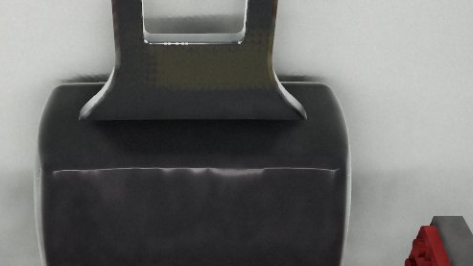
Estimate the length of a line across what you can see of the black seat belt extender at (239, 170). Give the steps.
Physical size ≈ 4.5 cm
Endpoints: (33, 170), (351, 170)
Apparent size = 351 - 33 = 318 px
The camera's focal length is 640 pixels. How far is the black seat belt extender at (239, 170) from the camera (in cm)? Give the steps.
Depth = focal length · physical size / apparent size = 640 · 4.5 / 318 = 9.1 cm
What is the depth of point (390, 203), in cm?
12.9
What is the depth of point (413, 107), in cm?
11.2
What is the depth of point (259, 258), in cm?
9.6
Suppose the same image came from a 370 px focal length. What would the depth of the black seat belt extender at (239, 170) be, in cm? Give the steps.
Depth = focal length · physical size / apparent size = 370 · 4.5 / 318 = 5.2 cm
